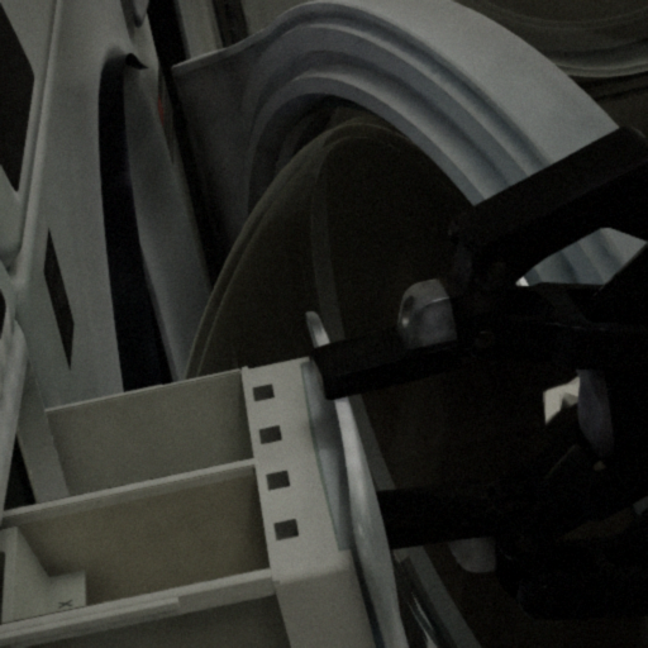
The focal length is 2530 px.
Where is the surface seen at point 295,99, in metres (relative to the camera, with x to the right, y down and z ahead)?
(-0.013, -0.105, 1.188)

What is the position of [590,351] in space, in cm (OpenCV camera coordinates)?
(7.0, 0.7, 66.6)

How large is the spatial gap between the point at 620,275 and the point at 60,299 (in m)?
0.21

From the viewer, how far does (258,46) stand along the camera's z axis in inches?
49.81

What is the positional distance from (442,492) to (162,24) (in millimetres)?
1348

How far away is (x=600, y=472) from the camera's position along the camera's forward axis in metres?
0.69

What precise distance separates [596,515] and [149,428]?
0.444ft

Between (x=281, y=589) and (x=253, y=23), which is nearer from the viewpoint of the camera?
(x=281, y=589)

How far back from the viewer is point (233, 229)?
1.42 meters

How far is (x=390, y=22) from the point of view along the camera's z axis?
3.583ft

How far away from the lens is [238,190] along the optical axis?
136.0 cm

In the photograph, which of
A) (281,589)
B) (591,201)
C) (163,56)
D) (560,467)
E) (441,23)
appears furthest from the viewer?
(163,56)

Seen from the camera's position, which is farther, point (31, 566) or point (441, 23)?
point (441, 23)

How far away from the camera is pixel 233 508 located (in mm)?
673

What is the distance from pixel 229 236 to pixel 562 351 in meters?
0.78

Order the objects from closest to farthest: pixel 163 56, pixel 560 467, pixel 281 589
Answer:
1. pixel 281 589
2. pixel 560 467
3. pixel 163 56

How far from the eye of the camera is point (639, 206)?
658 mm

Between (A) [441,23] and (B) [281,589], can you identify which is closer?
(B) [281,589]

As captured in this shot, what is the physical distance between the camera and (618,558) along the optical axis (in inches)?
28.31

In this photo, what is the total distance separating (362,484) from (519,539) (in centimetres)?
8.3

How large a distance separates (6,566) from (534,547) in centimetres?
14.4

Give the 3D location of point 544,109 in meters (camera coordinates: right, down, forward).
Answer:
(0.089, -0.086, 1.020)

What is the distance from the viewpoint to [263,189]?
129.0 cm
